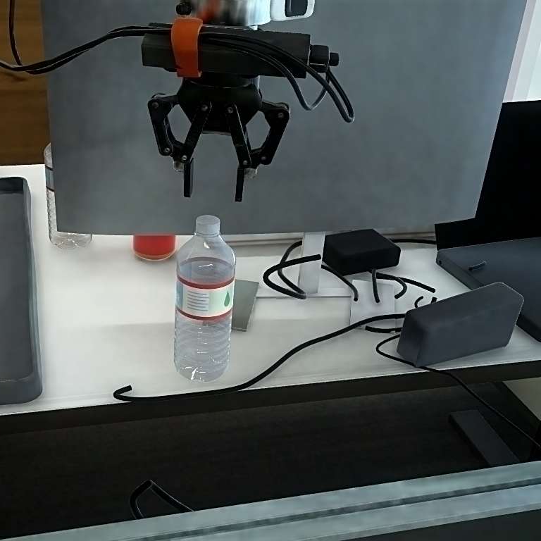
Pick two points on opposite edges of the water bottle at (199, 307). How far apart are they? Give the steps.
Physical span ≈ 6.4 cm
Opposite edges: (175, 307), (232, 309)
Span in the image = √((232 − 175)² + (309 − 307)²) = 57 px
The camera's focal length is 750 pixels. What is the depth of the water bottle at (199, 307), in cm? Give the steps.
Distance = focal length × physical span / span in the image = 750 × 6.4 / 57 = 84.2 cm
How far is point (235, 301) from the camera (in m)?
1.029
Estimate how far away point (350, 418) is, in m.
1.971
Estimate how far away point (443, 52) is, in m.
0.896
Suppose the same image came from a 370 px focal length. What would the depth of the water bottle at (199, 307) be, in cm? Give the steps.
Distance = focal length × physical span / span in the image = 370 × 6.4 / 57 = 41.5 cm
